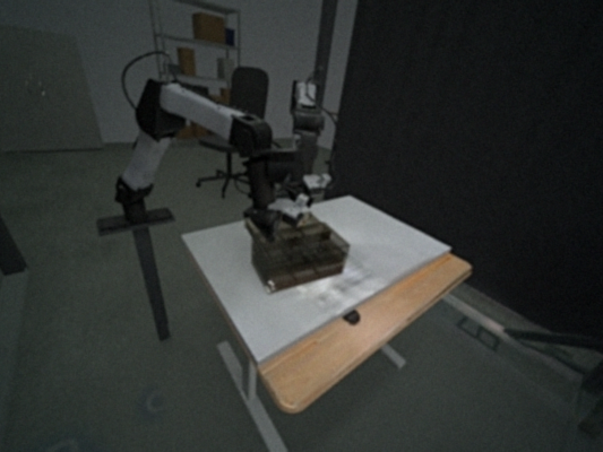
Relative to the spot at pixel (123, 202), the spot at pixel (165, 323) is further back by 0.32 m.
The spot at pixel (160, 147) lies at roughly 0.63 m from the camera.
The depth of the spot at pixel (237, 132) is 0.50 m.
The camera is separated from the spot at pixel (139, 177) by 0.68 m.
